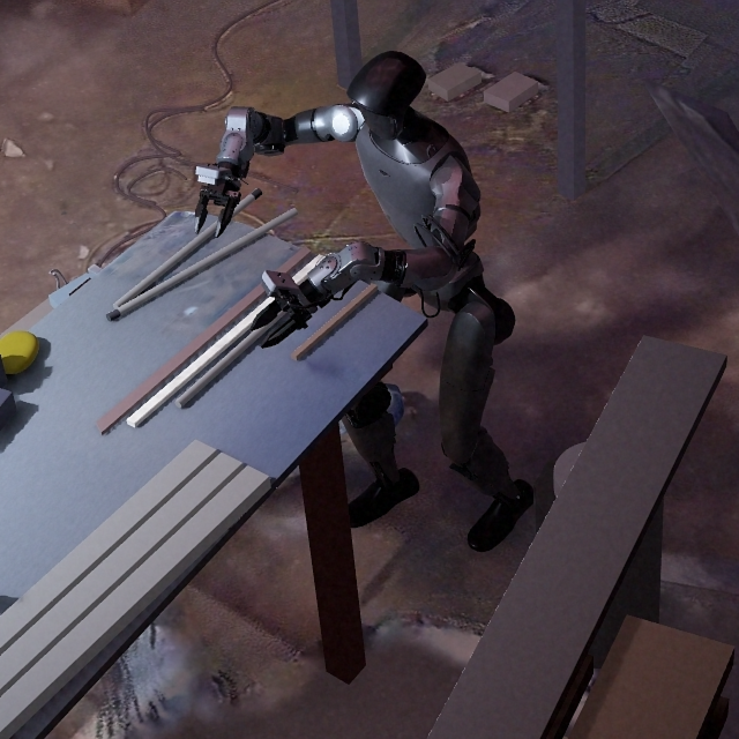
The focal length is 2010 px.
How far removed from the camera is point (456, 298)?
3976mm

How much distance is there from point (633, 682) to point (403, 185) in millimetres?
1066

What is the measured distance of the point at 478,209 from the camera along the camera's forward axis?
3.833m

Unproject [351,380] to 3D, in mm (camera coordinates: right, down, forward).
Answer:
(-33, 20, 3681)

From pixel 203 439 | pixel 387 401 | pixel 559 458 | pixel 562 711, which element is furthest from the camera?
pixel 387 401

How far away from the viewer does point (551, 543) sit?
332.8 cm

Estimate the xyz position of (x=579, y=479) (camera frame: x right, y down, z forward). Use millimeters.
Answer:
(358, 188, 3431)

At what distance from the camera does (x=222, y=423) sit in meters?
3.621

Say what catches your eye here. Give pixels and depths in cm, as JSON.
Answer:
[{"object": "small block", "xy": [519, 86], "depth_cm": 546.5}, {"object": "dusty-pink strip", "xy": [206, 336], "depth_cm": 378.8}, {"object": "pale dowel", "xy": [111, 316], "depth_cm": 384.3}, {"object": "white lath", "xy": [202, 364], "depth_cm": 372.6}]

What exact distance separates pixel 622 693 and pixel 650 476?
1.473ft

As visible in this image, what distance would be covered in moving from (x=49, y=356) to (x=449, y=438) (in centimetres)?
83.7

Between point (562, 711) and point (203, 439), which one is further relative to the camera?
point (203, 439)

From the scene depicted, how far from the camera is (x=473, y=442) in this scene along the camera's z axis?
13.454 ft

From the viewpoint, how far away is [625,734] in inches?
120.68

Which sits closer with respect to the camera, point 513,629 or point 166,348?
point 513,629

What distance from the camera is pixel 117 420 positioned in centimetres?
363.8

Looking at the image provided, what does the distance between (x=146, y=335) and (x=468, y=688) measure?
106.7 cm

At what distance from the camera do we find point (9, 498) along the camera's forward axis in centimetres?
351.7
